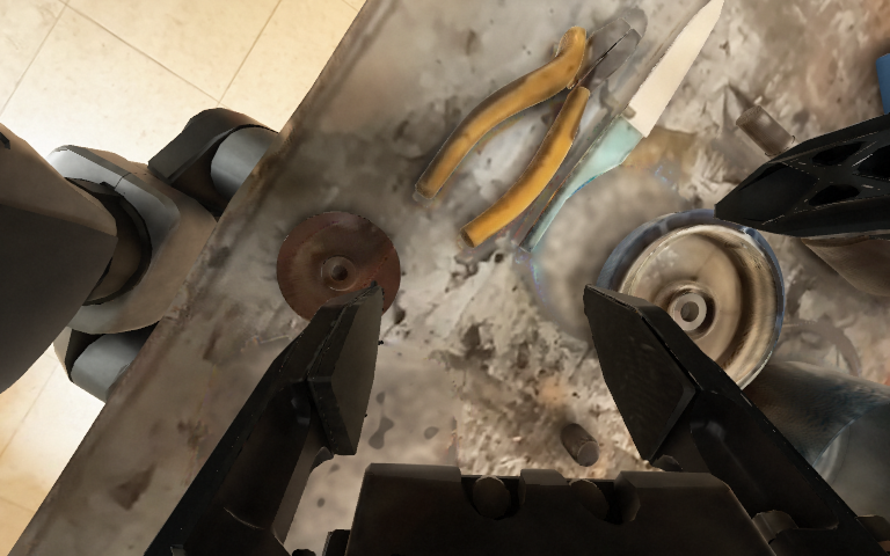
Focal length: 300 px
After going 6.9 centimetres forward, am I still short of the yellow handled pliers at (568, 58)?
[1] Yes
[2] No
1
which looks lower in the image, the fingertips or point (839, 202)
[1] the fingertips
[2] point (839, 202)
1
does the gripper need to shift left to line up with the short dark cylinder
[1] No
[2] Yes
1
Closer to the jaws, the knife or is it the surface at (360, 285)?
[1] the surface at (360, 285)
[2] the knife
1
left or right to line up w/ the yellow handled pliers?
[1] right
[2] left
1
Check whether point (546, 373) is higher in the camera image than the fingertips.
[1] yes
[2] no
2
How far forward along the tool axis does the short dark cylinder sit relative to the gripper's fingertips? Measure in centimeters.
0.5 centimetres.
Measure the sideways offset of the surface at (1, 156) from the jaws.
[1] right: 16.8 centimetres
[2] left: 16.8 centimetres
2
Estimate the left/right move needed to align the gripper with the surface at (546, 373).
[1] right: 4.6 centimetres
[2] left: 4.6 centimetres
1
